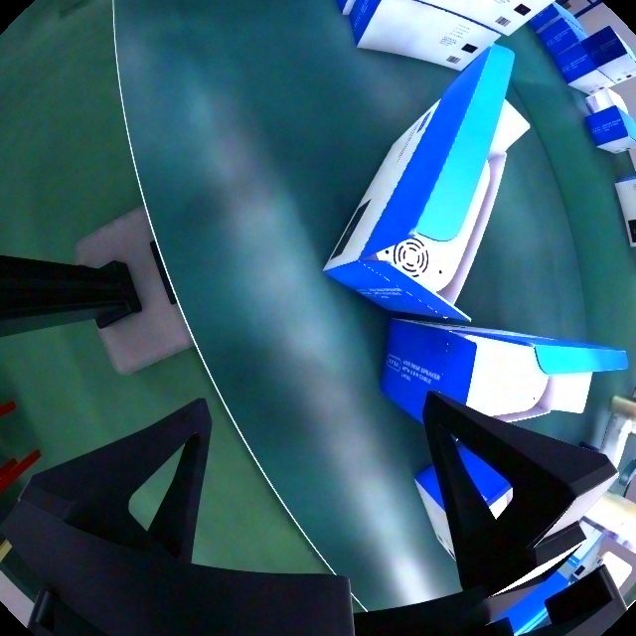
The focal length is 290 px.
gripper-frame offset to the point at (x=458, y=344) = 102 mm to the right, 16 mm down and 76 mm forward
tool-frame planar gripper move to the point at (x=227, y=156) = 87 mm to the left and 124 mm up
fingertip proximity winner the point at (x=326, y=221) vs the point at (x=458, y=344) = the point at (x=458, y=344)
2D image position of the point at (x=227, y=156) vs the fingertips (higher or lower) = higher
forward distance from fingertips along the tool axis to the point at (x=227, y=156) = 221 mm
